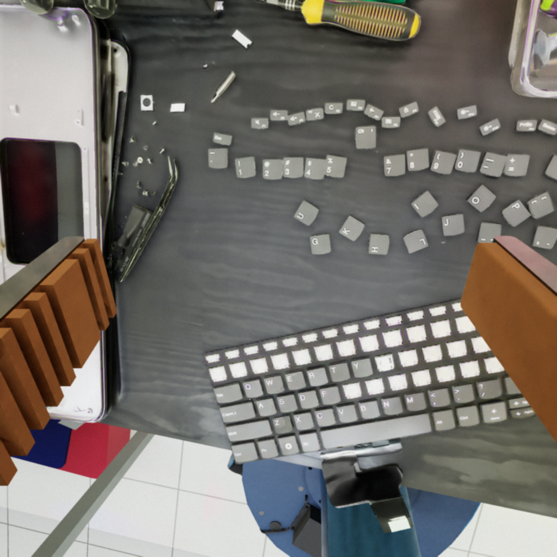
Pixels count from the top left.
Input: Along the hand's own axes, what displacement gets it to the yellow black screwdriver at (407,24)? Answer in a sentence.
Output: The hand-frame displacement from the fingertips to the yellow black screwdriver at (407,24) is 82mm right, 52mm up and 242mm forward.
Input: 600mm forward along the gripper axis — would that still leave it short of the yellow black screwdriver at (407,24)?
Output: No
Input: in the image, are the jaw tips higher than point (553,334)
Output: Yes.
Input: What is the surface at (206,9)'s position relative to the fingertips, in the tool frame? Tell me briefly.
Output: 54mm left, 62mm up and 267mm forward from the fingertips.
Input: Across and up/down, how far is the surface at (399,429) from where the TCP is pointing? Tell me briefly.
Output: Approximately 99mm right and 237mm down.
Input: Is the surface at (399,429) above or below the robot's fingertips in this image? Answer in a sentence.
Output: The surface at (399,429) appears below the robot's fingertips in the image.
